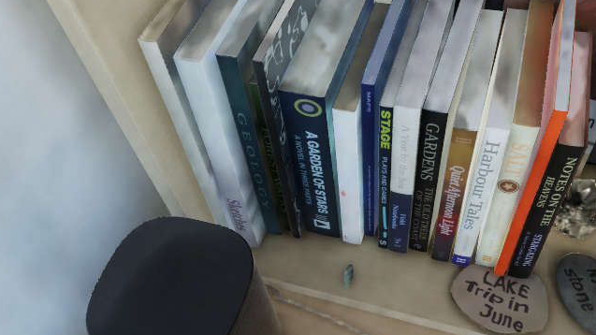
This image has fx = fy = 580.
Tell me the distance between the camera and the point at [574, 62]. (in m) 0.449 m.
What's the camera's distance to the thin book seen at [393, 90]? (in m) 0.435 m.
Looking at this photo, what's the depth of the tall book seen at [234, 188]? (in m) 0.527 m.
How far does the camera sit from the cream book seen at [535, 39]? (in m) 0.449 m.
